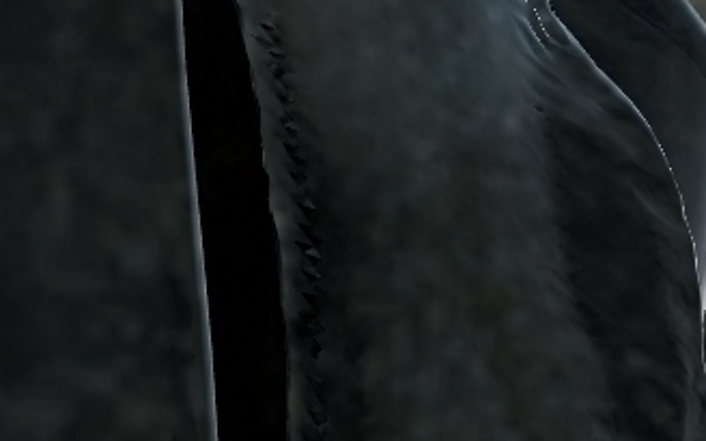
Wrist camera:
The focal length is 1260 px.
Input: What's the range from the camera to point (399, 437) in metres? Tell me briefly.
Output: Close to 0.133 meters.
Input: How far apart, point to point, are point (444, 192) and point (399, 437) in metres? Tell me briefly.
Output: 0.033 meters or so.
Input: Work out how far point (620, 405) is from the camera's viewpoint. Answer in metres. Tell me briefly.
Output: Roughly 0.154 meters.
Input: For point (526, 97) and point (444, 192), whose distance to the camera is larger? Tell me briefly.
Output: My answer is point (526, 97).
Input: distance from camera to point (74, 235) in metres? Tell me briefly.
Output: 0.135 meters, roughly.
